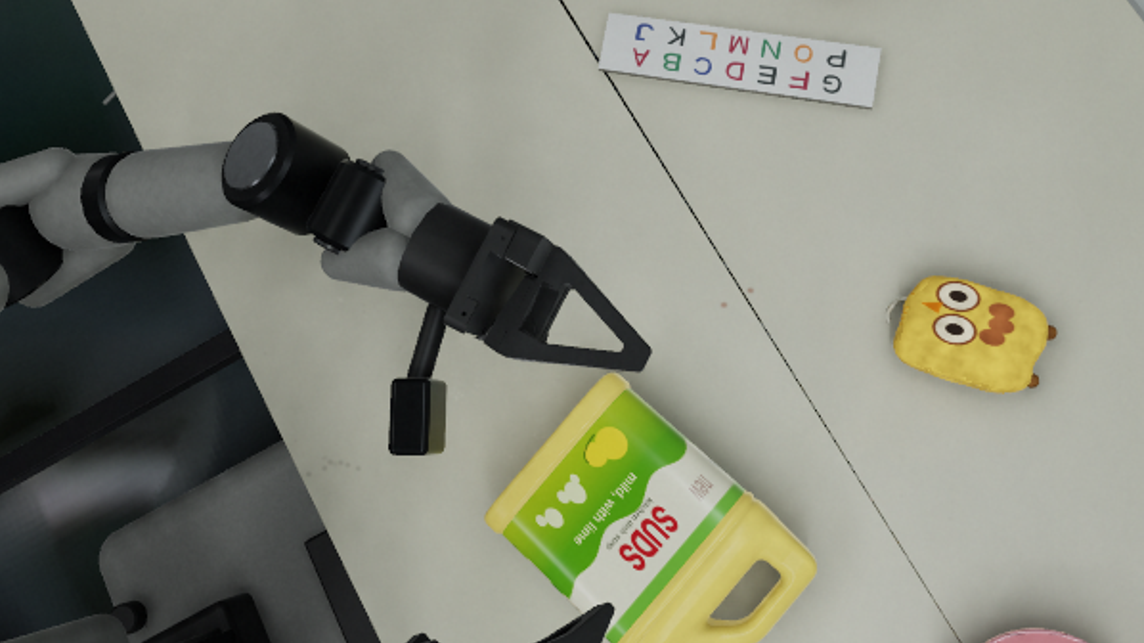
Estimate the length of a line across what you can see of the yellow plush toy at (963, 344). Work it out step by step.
Actual span ≈ 7.7 cm
Endpoints: (952, 382), (983, 285)
Apparent span = √((983 - 952)² + (382 - 285)²) = 102 px
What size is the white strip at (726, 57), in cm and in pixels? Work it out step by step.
Actual span ≈ 23.2 cm
Endpoints: (602, 40), (876, 79)
Apparent span = √((876 - 602)² + (79 - 40)²) = 277 px
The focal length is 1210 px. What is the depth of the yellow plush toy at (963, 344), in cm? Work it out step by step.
Depth = focal length · actual span / apparent span = 1210 · 7.7 / 102 = 91.3 cm
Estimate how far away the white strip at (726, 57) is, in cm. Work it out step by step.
Depth = focal length · actual span / apparent span = 1210 · 23.2 / 277 = 101.3 cm
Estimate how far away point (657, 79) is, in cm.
103.2
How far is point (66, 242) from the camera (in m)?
0.865
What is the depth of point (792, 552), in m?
0.881
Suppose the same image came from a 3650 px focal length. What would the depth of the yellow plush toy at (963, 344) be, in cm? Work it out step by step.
Depth = focal length · actual span / apparent span = 3650 · 7.7 / 102 = 275.5 cm
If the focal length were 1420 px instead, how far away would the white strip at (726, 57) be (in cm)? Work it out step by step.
Depth = focal length · actual span / apparent span = 1420 · 23.2 / 277 = 118.9 cm
